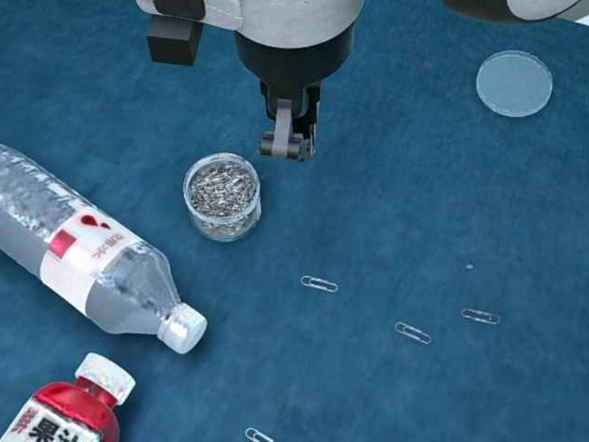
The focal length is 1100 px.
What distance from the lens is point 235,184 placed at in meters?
0.854

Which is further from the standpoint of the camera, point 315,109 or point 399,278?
point 399,278

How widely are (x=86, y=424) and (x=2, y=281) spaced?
0.171 m

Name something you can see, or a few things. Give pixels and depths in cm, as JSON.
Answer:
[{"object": "clear round lid", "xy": [522, 81], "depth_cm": 91.4}, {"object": "clear water bottle", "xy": [141, 276], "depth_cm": 77.4}, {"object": "clear round container", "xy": [240, 219], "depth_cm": 83.0}]

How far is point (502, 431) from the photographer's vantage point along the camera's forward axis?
0.781 meters

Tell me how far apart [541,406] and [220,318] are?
24.3cm

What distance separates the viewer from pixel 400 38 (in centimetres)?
93.9

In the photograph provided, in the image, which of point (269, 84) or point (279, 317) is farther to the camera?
point (279, 317)

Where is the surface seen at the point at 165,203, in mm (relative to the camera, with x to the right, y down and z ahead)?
(-103, -14, 872)

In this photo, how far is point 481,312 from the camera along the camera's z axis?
821 millimetres

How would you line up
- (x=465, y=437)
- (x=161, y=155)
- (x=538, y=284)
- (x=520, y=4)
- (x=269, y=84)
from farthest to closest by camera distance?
(x=161, y=155), (x=538, y=284), (x=465, y=437), (x=269, y=84), (x=520, y=4)

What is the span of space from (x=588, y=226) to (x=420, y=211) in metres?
0.130

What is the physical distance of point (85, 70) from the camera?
36.74 inches

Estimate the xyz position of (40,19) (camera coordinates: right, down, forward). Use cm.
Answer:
(-22.1, -17.6, 95.9)

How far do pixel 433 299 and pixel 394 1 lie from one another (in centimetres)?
28.2

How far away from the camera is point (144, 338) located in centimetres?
82.0

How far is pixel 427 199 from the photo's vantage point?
867 millimetres

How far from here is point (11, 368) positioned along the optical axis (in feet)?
2.665
